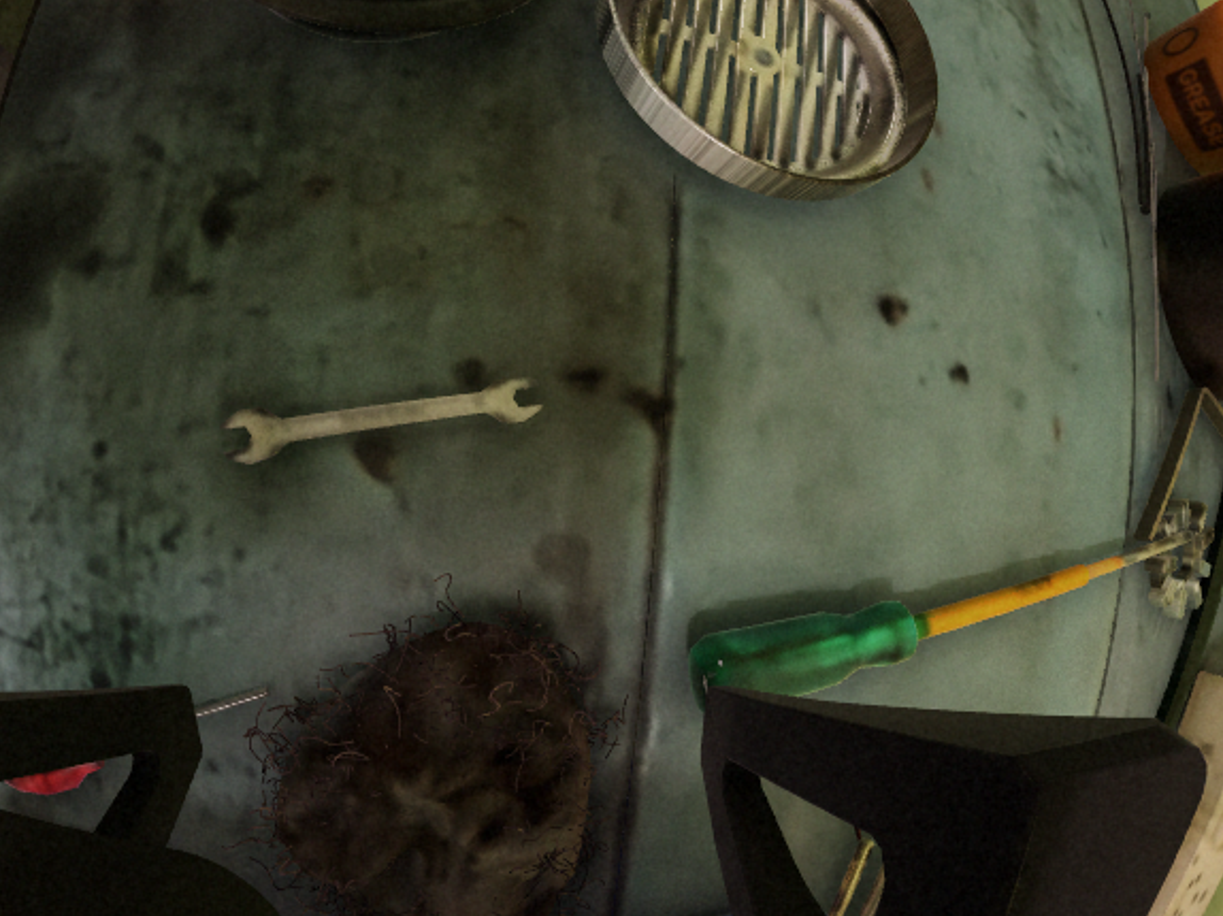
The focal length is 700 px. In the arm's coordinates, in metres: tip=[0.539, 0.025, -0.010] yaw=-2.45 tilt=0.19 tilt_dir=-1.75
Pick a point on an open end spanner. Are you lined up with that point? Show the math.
Open end spanner: pixel (493, 403)
Going straight down, the gripper lands at: (437, 614)
Gap right in the picture ≈ 0.016 m
Gap up in the picture ≈ 0.059 m
Picture right, in the arm's axes = (cos(yaw), sin(yaw)) = (cos(-2.45), sin(-2.45)) = (-0.770, -0.638)
Picture up, in the arm's axes = (-sin(yaw), cos(yaw)) = (0.638, -0.770)
Move = gap right × picture right + gap up × picture up = 0.016 × (-0.770, -0.638) + 0.059 × (0.638, -0.770) = (0.025, -0.056) m
New position = tip + move = (0.539, 0.025) + (0.025, -0.056) = (0.564, -0.031) m
Length of the move = √(0.025² + (-0.056)²) = 0.061 m
Lined up (within 0.02 m)? 0.061 ≥ 0.02, so no
